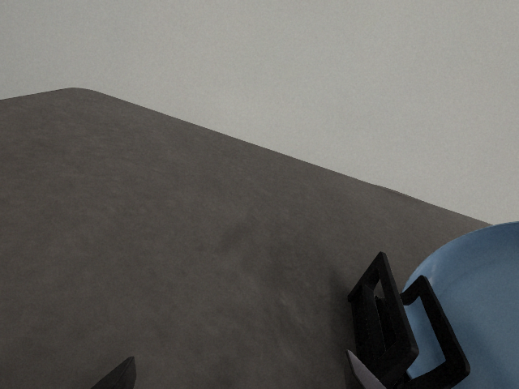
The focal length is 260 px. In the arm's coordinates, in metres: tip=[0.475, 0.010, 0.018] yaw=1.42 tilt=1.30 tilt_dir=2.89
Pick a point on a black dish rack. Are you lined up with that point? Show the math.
Black dish rack: pixel (374, 344)
Going straight down, the gripper lands: below the picture
Error right in the picture ≈ 0.141 m
Error up in the picture ≈ 0.077 m
Picture right, in the arm's axes = (cos(yaw), sin(yaw)) = (cos(1.42), sin(1.42)) = (0.150, 0.989)
Picture up, in the arm's axes = (-sin(yaw), cos(yaw)) = (-0.989, 0.150)
Move = error right × picture right + error up × picture up = 0.141 × (0.150, 0.989) + 0.077 × (-0.989, 0.150) = (-0.055, 0.151) m
New position = tip + move = (0.475, 0.010) + (-0.055, 0.151) = (0.420, 0.161) m
Length of the move = √((-0.055)² + 0.151²) = 0.161 m
Lined up (within 0.02 m)? 0.161 ≥ 0.02, so no
